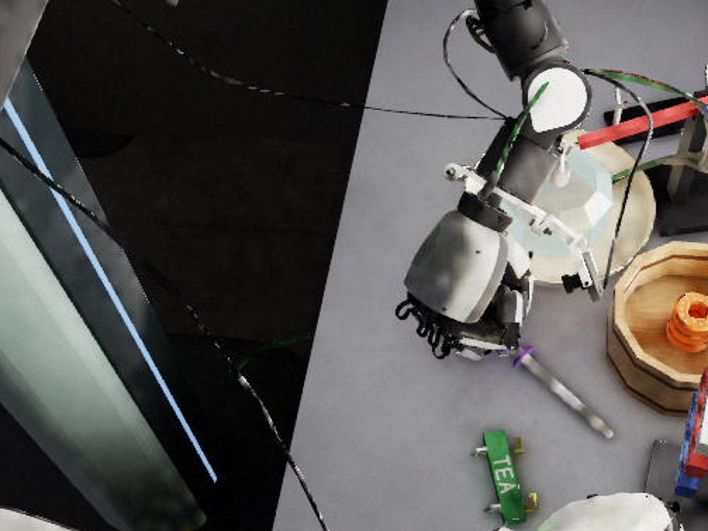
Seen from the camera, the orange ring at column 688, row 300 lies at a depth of 928 mm.
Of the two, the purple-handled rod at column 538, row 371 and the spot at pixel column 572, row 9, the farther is the spot at pixel column 572, row 9.
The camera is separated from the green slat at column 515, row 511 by 898 mm.
